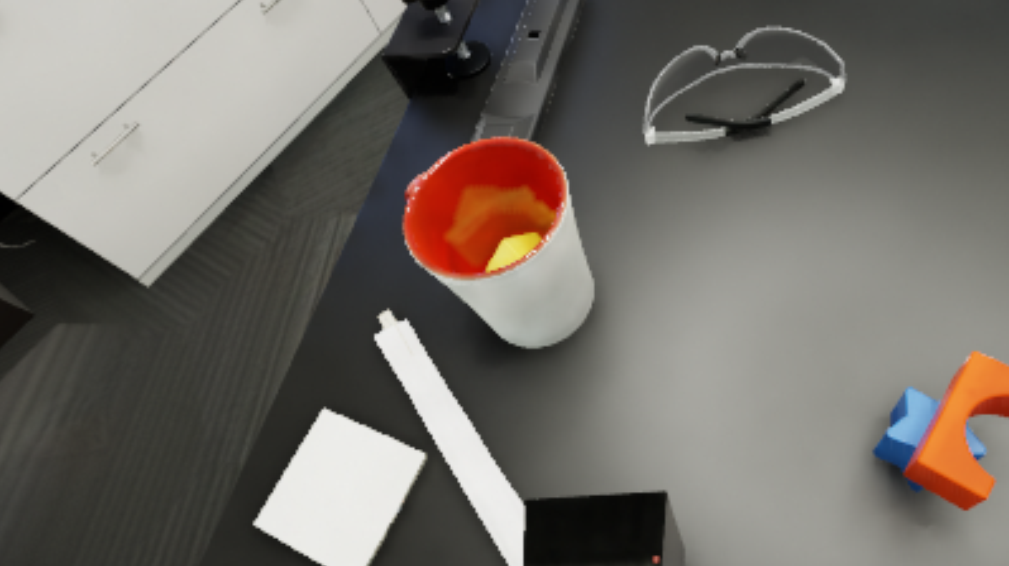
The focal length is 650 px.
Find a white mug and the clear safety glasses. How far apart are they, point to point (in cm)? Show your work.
White mug: at (466, 236), depth ≈ 39.8 cm
Clear safety glasses: at (775, 39), depth ≈ 46.7 cm
Gap across the image ≈ 25.3 cm
Depth gap = 46.7 - 39.8 = 6.9 cm
Distance = sqrt(gap across the image^2 + depth gap^2) = sqrt(25.3^2 + 6.9^2) = 26.2 cm
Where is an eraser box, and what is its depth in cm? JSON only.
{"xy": [625, 531], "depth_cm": 23.3}
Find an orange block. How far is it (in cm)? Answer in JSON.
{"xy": [969, 486], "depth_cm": 26.9}
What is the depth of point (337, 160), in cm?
173.5
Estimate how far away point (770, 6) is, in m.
0.520
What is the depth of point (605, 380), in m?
0.397
